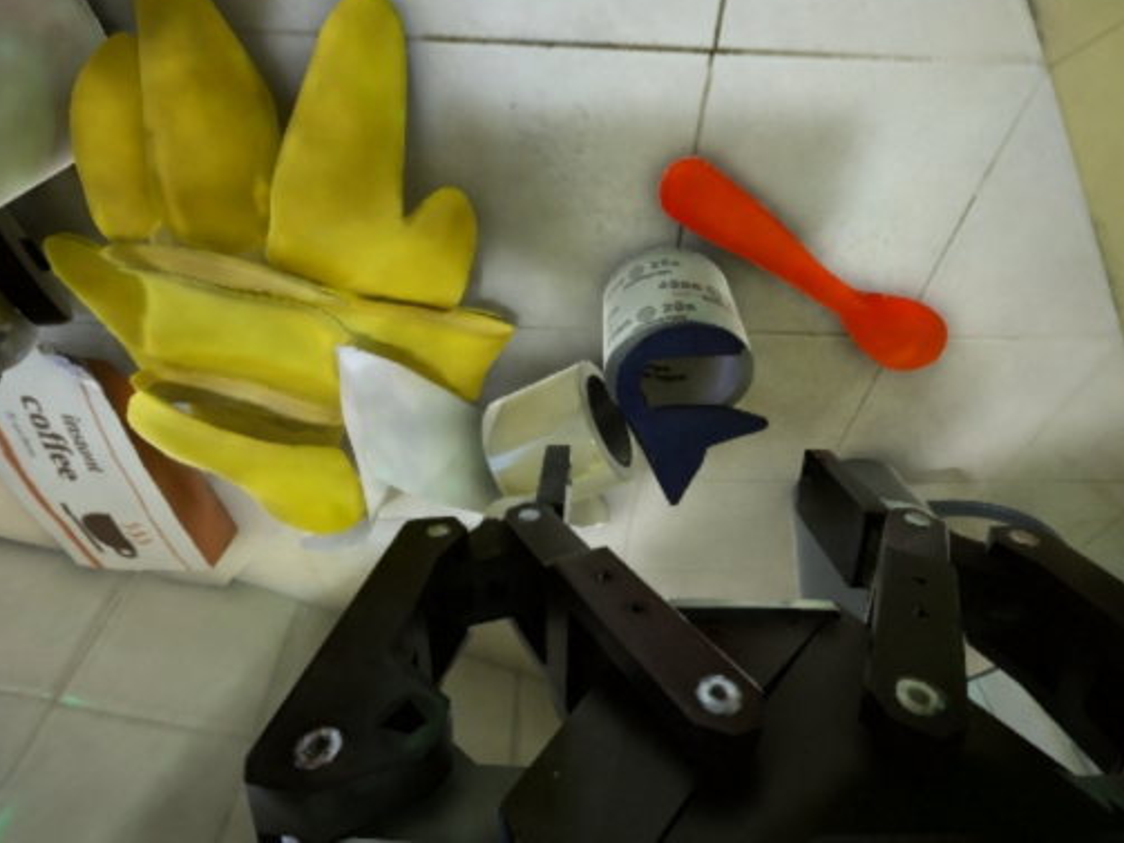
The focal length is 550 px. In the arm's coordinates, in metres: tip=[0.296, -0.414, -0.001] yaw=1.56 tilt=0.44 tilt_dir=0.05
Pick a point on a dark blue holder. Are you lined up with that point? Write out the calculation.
Dark blue holder: at (678, 314)
Spot straight below the gripper: (649, 304)
Error right in the picture ≈ 0.002 m
Error up in the picture ≈ 0.029 m
Picture right, in the arm's axes = (cos(yaw), sin(yaw)) = (cos(1.56), sin(1.56)) = (0.011, 1.000)
Picture up, in the arm's axes = (-sin(yaw), cos(yaw)) = (-1.000, 0.011)
Move = error right × picture right + error up × picture up = 0.002 × (0.011, 1.000) + 0.029 × (-1.000, 0.011) = (-0.029, 0.002) m
Target = tip + move = (0.296, -0.414) + (-0.029, 0.002) = (0.267, -0.412) m
Distance to move = √((-0.029)² + 0.002²) = 0.029 m
Lined up (within 0.02 m)? 0.029 ≥ 0.02, so no
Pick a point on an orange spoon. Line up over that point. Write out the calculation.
Orange spoon: at (713, 200)
Spot straight below the gripper: (649, 304)
Error right in the picture ≈ 0.017 m
Error up in the picture ≈ 0.049 m
Picture right, in the arm's axes = (cos(yaw), sin(yaw)) = (cos(1.56), sin(1.56)) = (0.011, 1.000)
Picture up, in the arm's axes = (-sin(yaw), cos(yaw)) = (-1.000, 0.011)
Move = error right × picture right + error up × picture up = 0.017 × (0.011, 1.000) + 0.049 × (-1.000, 0.011) = (-0.049, 0.018) m
Target = tip + move = (0.296, -0.414) + (-0.049, 0.018) = (0.247, -0.396) m
Distance to move = √((-0.049)² + 0.018²) = 0.052 m
Already lined up (within 0.02 m)? 0.052 ≥ 0.02, so no
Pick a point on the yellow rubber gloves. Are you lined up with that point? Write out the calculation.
Yellow rubber gloves: at (329, 209)
Spot straight below the gripper: (649, 304)
Error right in the picture ≈ -0.107 m
Error up in the picture ≈ 0.059 m
Picture right, in the arm's axes = (cos(yaw), sin(yaw)) = (cos(1.56), sin(1.56)) = (0.011, 1.000)
Picture up, in the arm's axes = (-sin(yaw), cos(yaw)) = (-1.000, 0.011)
Move = error right × picture right + error up × picture up = -0.107 × (0.011, 1.000) + 0.059 × (-1.000, 0.011) = (-0.060, -0.106) m
Target = tip + move = (0.296, -0.414) + (-0.060, -0.106) = (0.236, -0.520) m
Distance to move = √((-0.060)² + (-0.106)²) = 0.122 m
Lined up (within 0.02 m)? 0.122 ≥ 0.02, so no
